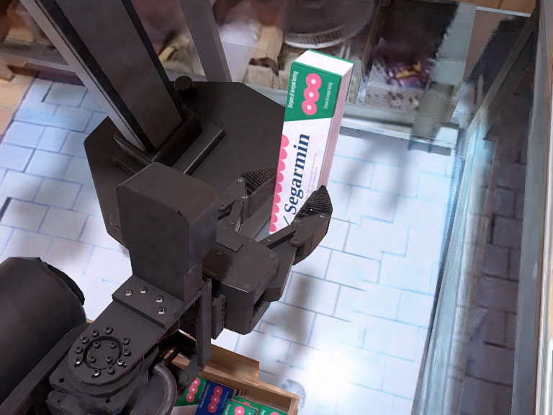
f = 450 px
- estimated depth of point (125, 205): 0.24 m.
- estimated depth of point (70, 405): 0.25 m.
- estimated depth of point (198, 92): 1.35 m.
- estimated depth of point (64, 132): 1.68 m.
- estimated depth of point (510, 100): 1.56 m.
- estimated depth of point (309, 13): 1.48 m.
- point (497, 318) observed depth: 1.29 m.
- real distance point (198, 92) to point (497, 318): 1.09 m.
